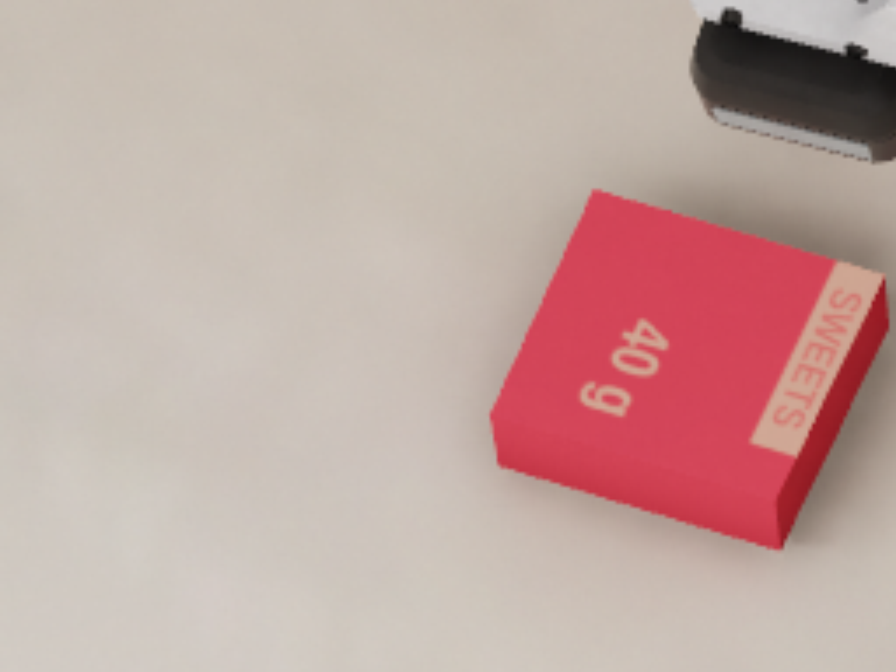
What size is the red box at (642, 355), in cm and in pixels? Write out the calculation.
Physical span ≈ 6.5 cm
Endpoints: (532, 322), (843, 416)
Apparent span = √((843 - 532)² + (416 - 322)²) = 325 px
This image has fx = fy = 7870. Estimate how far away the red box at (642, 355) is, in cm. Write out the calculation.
Distance from the camera = focal length × physical span / apparent span = 7870 × 6.5 / 325 = 157.4 cm
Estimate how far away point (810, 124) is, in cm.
143.5
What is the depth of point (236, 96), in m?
1.629
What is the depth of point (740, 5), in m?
1.428
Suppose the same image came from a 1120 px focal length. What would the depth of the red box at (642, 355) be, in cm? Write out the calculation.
Distance from the camera = focal length × physical span / apparent span = 1120 × 6.5 / 325 = 22.4 cm
